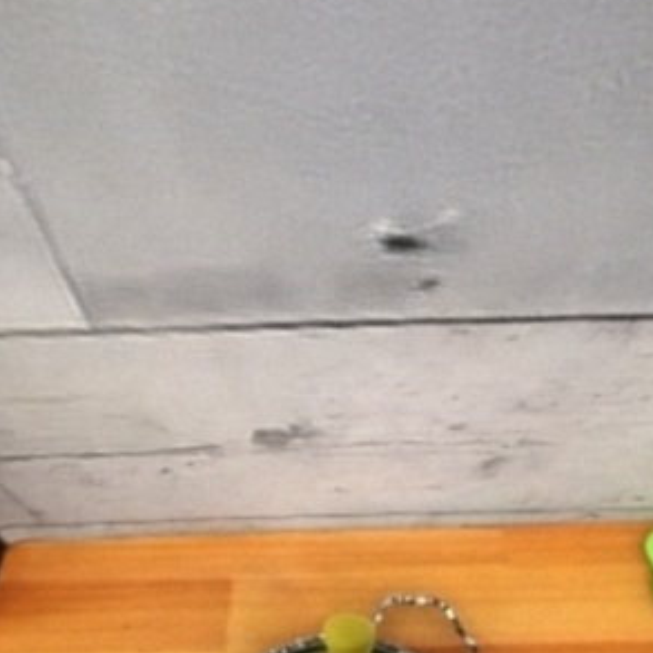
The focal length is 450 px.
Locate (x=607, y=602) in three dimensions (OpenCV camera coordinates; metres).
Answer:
(0.116, 0.117, 0.159)

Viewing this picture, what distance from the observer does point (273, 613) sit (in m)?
0.16

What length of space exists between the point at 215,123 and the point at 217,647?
0.17m

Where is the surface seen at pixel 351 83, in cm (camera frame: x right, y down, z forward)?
(0.4, -3.3, 8.2)

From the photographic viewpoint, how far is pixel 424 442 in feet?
0.47

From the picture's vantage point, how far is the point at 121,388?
0.402ft

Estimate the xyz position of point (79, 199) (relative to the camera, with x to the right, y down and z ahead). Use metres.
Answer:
(-0.046, -0.019, 0.091)

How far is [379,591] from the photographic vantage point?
0.16 meters

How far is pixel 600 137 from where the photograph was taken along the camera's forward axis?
8.8 centimetres

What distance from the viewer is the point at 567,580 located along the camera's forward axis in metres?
0.17

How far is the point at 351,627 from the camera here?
111 millimetres

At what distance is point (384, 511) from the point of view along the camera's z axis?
0.573 feet

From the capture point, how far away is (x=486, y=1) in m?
0.08
